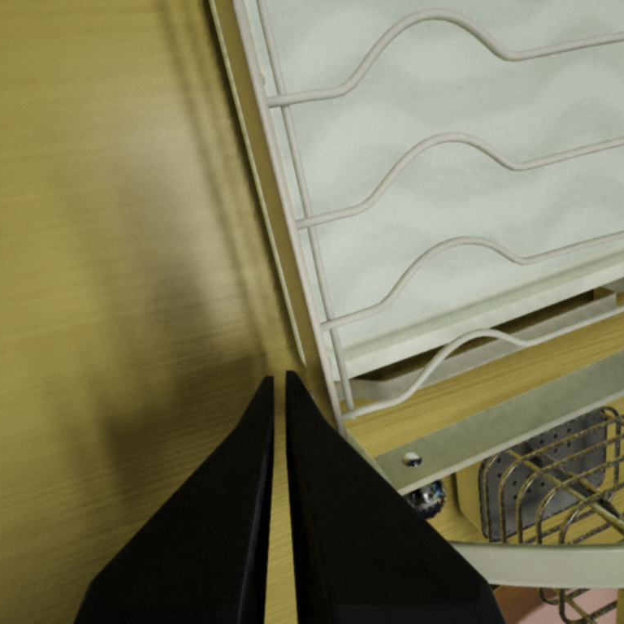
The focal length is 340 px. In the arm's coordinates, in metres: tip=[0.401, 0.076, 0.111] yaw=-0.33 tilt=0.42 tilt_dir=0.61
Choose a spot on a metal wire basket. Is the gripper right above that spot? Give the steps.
Metal wire basket: at (509, 484)
Spot straight below the gripper: (248, 338)
Offset right in the image ≈ 0.168 m
Offset up in the image ≈ -0.108 m
Image right, in the arm's axes = (cos(yaw), sin(yaw)) = (cos(-0.33), sin(-0.33)) = (0.946, -0.324)
Image up, in the arm's axes = (-sin(yaw), cos(yaw)) = (0.324, 0.946)
Move = offset right × image right + offset up × image up = 0.168 × (0.946, -0.324) + (-0.108) × (0.324, 0.946) = (0.124, -0.157) m
Goal = tip + move = (0.401, 0.076) + (0.124, -0.157) = (0.525, -0.081) m
Distance to move = √(0.124² + (-0.157)²) = 0.200 m
Lined up (within 0.02 m)? 0.200 ≥ 0.02, so no
